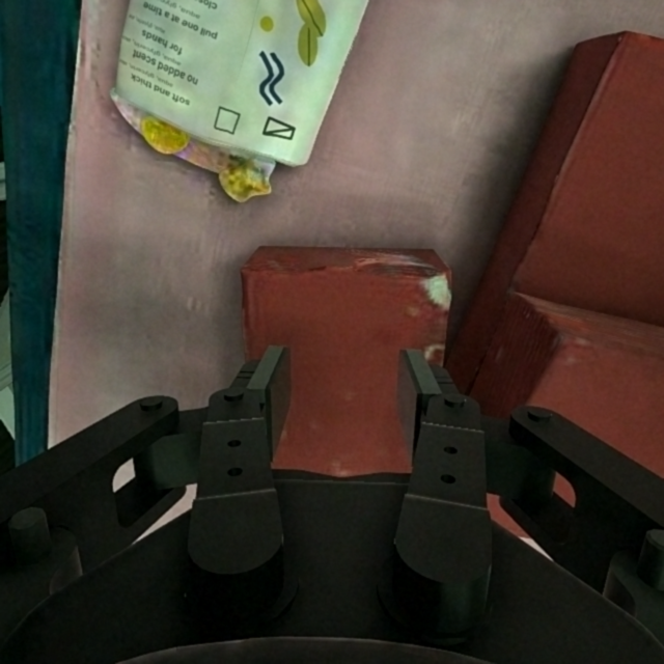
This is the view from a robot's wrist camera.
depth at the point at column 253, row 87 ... 0.227 m.
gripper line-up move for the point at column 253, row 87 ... 0.046 m left; 0.106 m up.
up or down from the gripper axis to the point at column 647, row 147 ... Up.
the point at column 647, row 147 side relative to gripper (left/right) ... Right.
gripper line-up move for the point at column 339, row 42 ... 0.004 m left; 0.125 m up.
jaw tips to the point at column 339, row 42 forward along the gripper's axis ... 0.111 m.
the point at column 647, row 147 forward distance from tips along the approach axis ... 0.095 m.
